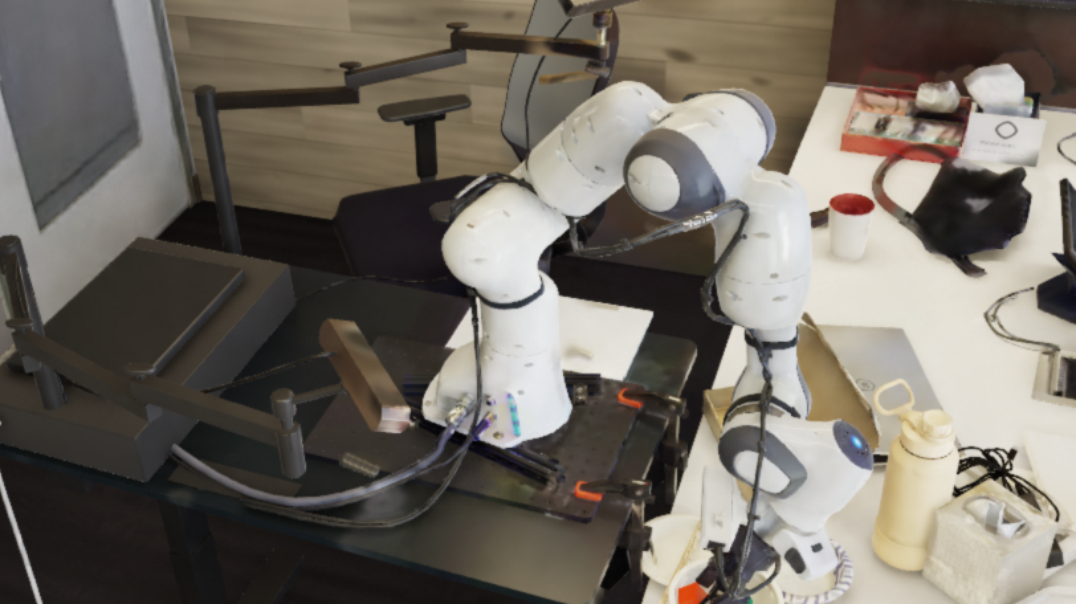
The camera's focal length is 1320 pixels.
the standing card at <1003, 133> vs the grey box at <971, 551>, which is further away
(A) the standing card
(B) the grey box
Answer:
(A)
What's the actual width of the grey box at <971, 551>?
(A) 0.10 m
(B) 0.19 m
(C) 0.03 m
(D) 0.06 m
Answer:
(B)
I want to know how far the water bottle at <892, 537> is from the camera.
(A) 0.49 m
(B) 0.96 m
(C) 1.88 m
Answer:
(C)
